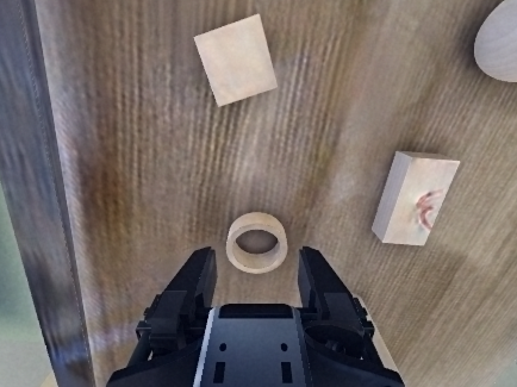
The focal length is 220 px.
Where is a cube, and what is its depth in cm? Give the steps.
Pixel: (235, 49)
Endpoints: (205, 71), (269, 50)
Size in pixels = √((269 − 205)² + (71 − 50)²) = 67 px
True size ≈ 2.9 cm
Distance from the camera = focal length × true size / size in pixels = 220 × 2.9 / 67 = 9.5 cm
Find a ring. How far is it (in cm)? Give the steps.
Pixel: (244, 261)
Endpoints: (256, 212), (256, 273)
Size in pixels = 273 − 212 = 61 px
True size ≈ 4.4 cm
Distance from the camera = focal length × true size / size in pixels = 220 × 4.4 / 61 = 15.9 cm
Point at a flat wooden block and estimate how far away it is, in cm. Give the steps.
Pixel: (415, 214)
Endpoints: (400, 244), (428, 153)
Size in pixels = √((428 − 400)² + (244 − 153)²) = 95 px
True size ≈ 6.1 cm
Distance from the camera = focal length × true size / size in pixels = 220 × 6.1 / 95 = 14.1 cm
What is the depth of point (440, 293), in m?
0.184
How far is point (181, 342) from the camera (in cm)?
9.0
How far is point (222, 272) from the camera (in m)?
0.174
